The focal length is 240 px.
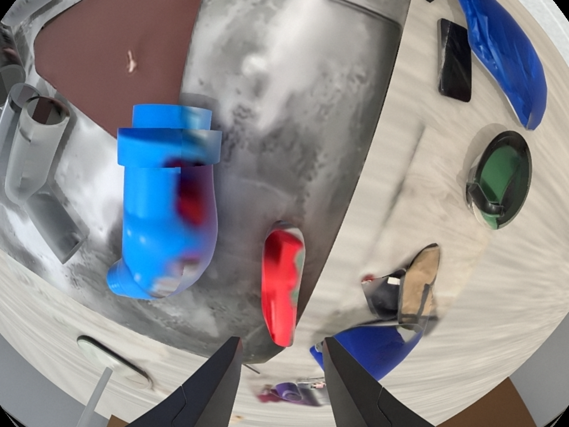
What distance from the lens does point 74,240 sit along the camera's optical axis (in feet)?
0.304

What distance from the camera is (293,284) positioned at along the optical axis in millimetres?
95

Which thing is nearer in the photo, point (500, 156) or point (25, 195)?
point (25, 195)

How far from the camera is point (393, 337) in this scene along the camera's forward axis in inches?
15.05

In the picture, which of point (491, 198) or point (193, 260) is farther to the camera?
point (491, 198)

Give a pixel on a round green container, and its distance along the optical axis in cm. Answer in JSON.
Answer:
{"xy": [505, 169], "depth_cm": 30.8}

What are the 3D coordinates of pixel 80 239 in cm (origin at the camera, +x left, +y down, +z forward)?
(11.3, 1.5, 9.6)

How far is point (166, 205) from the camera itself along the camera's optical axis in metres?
0.068

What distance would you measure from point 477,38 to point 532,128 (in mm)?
230

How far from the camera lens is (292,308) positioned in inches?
3.96

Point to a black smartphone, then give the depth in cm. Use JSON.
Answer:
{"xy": [454, 60], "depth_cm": 26.0}

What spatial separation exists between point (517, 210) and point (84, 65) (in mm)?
636

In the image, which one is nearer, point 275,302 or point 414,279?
point 275,302

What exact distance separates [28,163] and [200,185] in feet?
0.322

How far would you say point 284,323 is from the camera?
105mm

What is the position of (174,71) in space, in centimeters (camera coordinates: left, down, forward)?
(4.4, -5.7, 7.6)

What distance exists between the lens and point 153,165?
0.199 feet

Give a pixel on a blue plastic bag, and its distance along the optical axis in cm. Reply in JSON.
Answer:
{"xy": [497, 57], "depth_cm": 20.7}

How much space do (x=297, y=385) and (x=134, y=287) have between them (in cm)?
69.6

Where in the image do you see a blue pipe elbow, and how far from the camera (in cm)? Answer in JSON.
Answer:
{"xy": [173, 175], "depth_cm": 6.7}

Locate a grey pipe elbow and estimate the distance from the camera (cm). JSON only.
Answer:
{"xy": [33, 189], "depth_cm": 7.6}

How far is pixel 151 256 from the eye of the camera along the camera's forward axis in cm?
7.0
